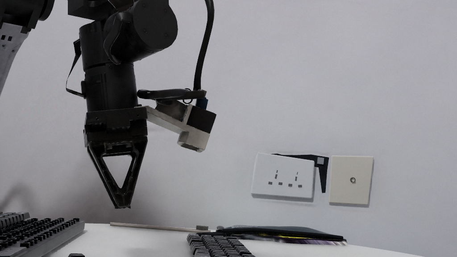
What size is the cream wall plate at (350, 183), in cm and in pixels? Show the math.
True size ≈ 8.9 cm
Edge pixels: (349, 203), (352, 155)
Size in the image = √((352 − 349)² + (203 − 155)²) = 48 px
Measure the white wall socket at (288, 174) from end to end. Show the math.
True size ≈ 13.7 cm
Edge pixels: (253, 172), (326, 177)
Size in the image = √((326 − 253)² + (177 − 172)²) = 73 px
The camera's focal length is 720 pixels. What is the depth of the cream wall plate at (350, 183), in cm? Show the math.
Depth = focal length × true size / size in the image = 720 × 8.9 / 48 = 133.5 cm
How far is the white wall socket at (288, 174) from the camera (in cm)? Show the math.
Depth = focal length × true size / size in the image = 720 × 13.7 / 73 = 135.1 cm
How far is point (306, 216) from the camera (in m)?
1.336
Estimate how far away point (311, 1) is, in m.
1.354
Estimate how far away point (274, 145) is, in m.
1.339
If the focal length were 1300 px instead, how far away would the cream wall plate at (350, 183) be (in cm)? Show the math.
Depth = focal length × true size / size in the image = 1300 × 8.9 / 48 = 241.0 cm
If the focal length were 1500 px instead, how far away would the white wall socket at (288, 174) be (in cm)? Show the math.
Depth = focal length × true size / size in the image = 1500 × 13.7 / 73 = 281.5 cm
